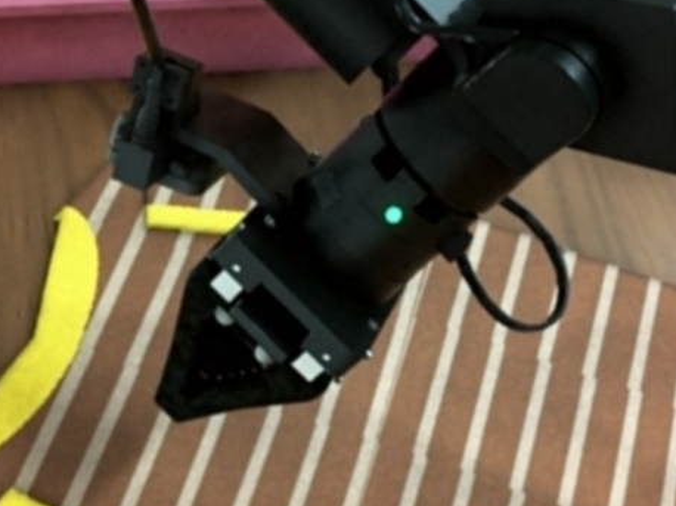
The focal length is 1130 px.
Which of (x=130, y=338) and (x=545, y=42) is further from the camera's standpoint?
(x=130, y=338)

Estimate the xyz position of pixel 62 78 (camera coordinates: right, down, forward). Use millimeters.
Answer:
(-173, -110, 713)

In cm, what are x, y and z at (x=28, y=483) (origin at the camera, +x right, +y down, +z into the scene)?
(-15.2, 11.4, 56.1)

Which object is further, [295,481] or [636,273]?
[636,273]

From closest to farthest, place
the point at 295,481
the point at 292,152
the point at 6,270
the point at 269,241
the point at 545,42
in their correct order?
1. the point at 545,42
2. the point at 269,241
3. the point at 292,152
4. the point at 295,481
5. the point at 6,270

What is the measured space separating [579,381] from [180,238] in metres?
0.239

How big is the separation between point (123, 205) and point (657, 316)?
0.317m

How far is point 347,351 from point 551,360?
0.260m

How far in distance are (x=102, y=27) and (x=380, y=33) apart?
349 mm

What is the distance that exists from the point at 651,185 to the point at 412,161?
1.213 feet

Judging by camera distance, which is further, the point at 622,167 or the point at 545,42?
the point at 622,167

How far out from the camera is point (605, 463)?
60.0 centimetres

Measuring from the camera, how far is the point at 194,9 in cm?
68.3

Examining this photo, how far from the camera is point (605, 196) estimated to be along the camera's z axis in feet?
2.325

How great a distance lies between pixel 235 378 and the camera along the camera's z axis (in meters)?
0.450

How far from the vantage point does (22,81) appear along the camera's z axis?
0.709 metres

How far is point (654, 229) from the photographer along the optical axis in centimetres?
69.8

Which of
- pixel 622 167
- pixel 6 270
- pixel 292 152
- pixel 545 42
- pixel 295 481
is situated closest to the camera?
pixel 545 42

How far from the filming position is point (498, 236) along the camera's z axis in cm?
67.6

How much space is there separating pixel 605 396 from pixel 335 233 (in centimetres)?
27.3

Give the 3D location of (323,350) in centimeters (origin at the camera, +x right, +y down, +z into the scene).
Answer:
(-0.5, 3.5, 40.2)

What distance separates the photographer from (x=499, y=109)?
1.085 ft

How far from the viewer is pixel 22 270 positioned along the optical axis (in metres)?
0.635
